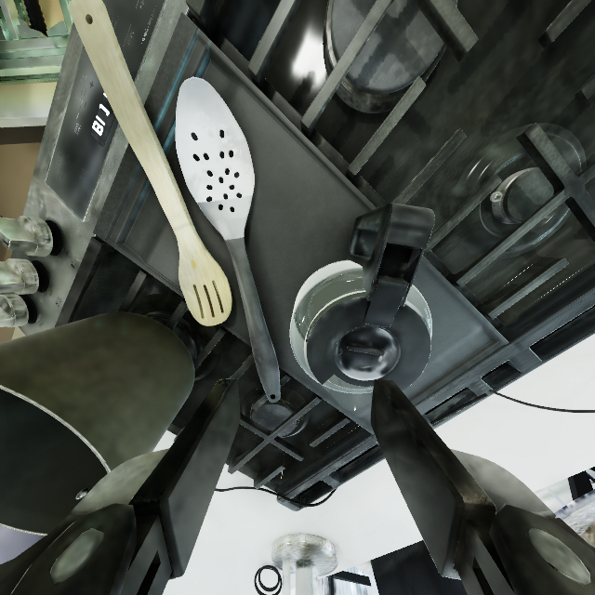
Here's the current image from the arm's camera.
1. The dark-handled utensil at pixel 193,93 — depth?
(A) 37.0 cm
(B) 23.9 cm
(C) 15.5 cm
(C) 15.5 cm
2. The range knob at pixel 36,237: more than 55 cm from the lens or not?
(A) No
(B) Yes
(A) No
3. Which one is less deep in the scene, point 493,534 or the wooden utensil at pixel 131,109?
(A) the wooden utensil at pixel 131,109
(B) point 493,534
(B) point 493,534
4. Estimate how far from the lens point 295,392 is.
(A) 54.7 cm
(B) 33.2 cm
(B) 33.2 cm
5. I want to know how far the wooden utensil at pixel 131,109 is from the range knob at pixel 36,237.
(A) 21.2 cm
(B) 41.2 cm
(A) 21.2 cm
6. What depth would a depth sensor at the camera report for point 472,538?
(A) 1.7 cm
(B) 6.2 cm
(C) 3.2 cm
(C) 3.2 cm
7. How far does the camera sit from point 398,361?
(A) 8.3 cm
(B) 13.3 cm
(B) 13.3 cm
